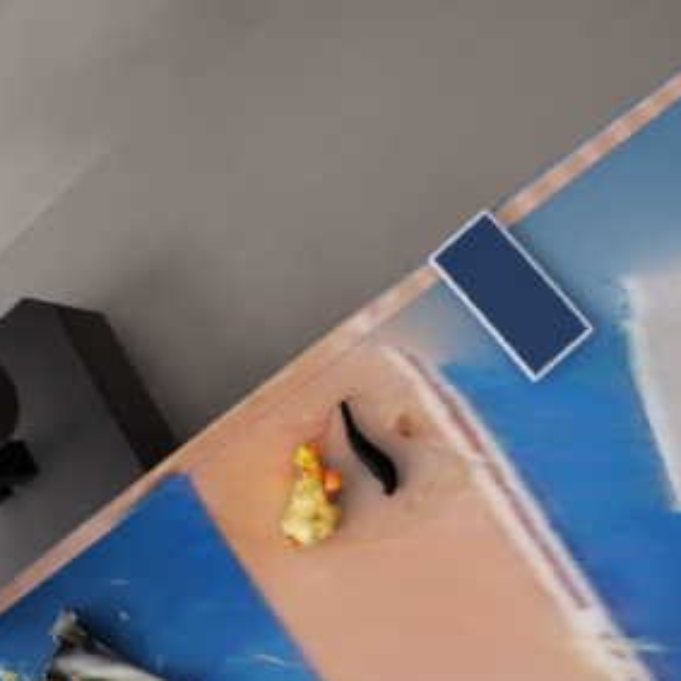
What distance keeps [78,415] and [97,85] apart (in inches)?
35.48

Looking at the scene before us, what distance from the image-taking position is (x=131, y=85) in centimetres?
177.1

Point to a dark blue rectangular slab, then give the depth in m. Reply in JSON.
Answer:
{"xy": [540, 333], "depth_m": 0.676}

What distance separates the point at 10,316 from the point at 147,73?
2.352 ft

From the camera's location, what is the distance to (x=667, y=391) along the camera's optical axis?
0.651 meters

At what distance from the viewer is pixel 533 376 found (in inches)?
26.61

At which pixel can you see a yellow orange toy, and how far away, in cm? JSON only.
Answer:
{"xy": [311, 508], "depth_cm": 70.3}

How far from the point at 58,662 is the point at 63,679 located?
0.026 m

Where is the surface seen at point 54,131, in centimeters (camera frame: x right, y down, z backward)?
(-77.6, -55.8, -181.9)

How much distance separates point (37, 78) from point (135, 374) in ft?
3.008

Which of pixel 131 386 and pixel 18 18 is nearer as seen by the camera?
pixel 131 386

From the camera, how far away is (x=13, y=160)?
184.6 centimetres

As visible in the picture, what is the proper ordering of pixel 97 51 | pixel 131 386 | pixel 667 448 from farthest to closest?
pixel 97 51, pixel 131 386, pixel 667 448

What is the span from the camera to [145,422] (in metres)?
1.545

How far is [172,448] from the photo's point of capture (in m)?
1.578

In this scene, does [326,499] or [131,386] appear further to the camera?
[131,386]

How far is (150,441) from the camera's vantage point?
4.950 feet

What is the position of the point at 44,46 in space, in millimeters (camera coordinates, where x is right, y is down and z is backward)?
(-850, -827, -1857)

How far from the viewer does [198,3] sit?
5.726ft
